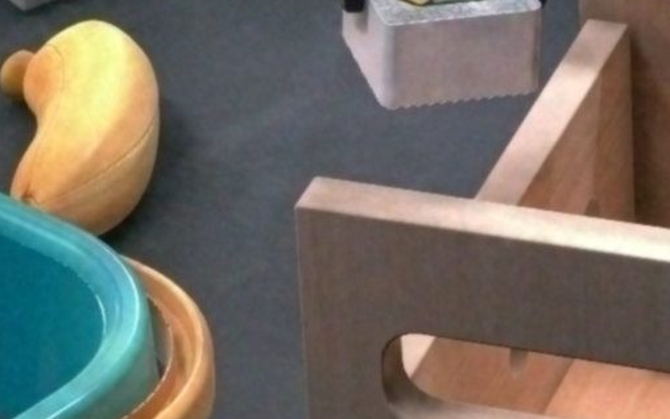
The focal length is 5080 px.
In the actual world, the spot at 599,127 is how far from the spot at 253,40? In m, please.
0.20

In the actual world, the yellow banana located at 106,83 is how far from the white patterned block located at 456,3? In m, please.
0.23

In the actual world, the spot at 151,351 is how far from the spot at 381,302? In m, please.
0.05

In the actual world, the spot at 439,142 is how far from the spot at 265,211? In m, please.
0.06

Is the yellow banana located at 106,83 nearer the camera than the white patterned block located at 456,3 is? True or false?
False.

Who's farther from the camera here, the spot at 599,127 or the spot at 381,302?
spot at 599,127

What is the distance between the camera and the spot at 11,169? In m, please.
1.35

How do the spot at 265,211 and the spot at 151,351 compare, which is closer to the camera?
spot at 151,351

